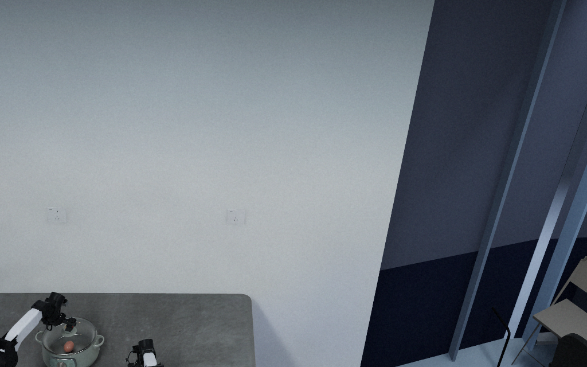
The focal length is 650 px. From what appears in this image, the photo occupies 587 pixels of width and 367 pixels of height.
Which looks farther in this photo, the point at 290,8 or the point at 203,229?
the point at 203,229

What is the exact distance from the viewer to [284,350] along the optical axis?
378.7cm

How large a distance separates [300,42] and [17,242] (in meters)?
1.70

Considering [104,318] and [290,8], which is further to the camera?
[104,318]

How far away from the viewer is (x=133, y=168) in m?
3.05

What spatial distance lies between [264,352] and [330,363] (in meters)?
0.41

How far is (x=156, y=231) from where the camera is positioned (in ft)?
10.68

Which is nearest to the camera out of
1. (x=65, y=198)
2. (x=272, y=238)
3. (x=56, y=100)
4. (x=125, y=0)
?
(x=125, y=0)

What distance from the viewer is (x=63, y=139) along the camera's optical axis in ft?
9.64

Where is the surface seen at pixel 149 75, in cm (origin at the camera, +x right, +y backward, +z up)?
(-62.5, -281.8, 46.8)

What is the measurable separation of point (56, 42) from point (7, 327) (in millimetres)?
1423

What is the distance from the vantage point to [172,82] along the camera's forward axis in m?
2.85

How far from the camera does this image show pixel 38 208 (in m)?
3.12

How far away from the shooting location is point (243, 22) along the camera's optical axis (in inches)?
107.75

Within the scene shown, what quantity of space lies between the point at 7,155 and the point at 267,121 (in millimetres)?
1195

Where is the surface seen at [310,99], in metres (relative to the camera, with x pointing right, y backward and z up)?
(0.077, -2.956, 0.382)

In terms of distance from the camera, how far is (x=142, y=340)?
2754 mm
